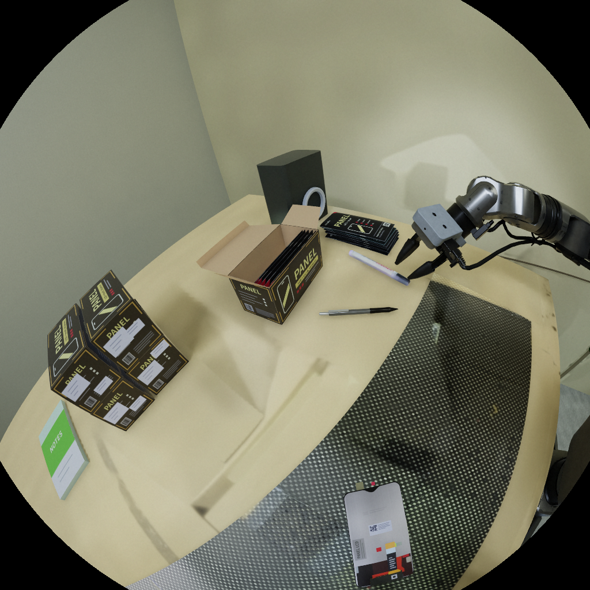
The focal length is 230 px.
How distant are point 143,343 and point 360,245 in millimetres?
493

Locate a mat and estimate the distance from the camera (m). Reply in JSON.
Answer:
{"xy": [449, 480], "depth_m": 0.186}

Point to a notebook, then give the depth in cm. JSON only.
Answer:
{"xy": [70, 432], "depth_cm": 27.2}

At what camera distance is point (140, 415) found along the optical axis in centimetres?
32.0

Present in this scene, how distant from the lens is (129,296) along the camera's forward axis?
0.28 m

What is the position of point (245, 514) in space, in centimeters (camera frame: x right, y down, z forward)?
(-6.4, 28.6, 20.3)

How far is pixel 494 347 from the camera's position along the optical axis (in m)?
0.29

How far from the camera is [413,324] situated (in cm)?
36.7

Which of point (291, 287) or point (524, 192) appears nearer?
point (524, 192)

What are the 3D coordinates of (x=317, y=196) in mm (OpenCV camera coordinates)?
(64, -275, 613)

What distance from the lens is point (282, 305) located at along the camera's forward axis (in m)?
0.40

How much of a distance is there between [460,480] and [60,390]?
55.7 centimetres

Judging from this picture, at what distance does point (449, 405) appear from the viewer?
0.26 m

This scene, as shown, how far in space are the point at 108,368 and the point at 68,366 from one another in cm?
6.5

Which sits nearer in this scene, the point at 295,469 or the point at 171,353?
the point at 295,469

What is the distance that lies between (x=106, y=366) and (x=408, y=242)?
1.611ft

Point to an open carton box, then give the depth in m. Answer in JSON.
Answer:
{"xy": [243, 264], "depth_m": 0.421}

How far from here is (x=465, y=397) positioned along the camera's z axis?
0.26 metres

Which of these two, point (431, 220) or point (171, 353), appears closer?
point (431, 220)

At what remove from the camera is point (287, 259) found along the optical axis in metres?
0.40
